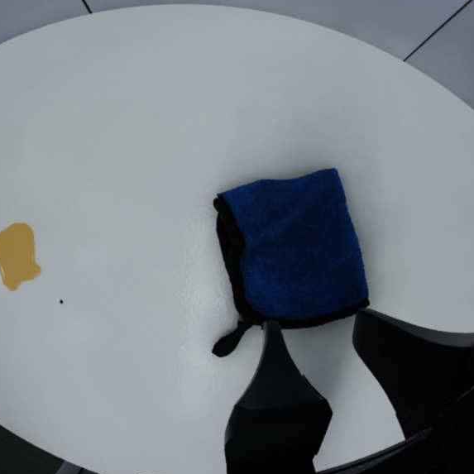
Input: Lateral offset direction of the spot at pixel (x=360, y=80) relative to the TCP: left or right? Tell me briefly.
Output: Right, judging by the image.
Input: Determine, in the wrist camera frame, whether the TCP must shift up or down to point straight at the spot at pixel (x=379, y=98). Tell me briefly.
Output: Up, in the image.
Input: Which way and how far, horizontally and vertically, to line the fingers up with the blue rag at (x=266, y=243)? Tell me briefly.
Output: It needs 0.6 inches left and 1.2 inches up.
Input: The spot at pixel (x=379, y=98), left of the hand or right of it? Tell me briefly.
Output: From what I can see, right.
